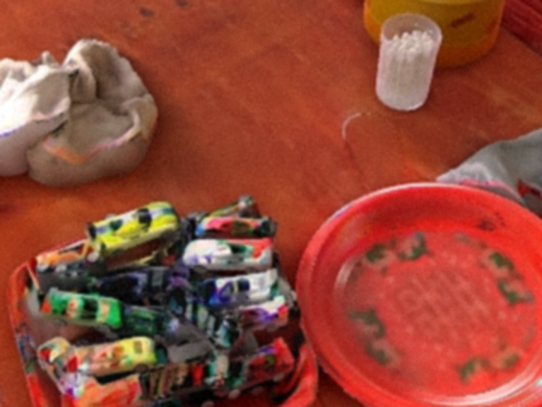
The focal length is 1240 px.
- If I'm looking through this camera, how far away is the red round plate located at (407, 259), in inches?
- About 40.9 in
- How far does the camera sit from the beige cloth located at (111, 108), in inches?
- About 44.0 in
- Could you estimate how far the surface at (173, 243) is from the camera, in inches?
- About 39.1 in
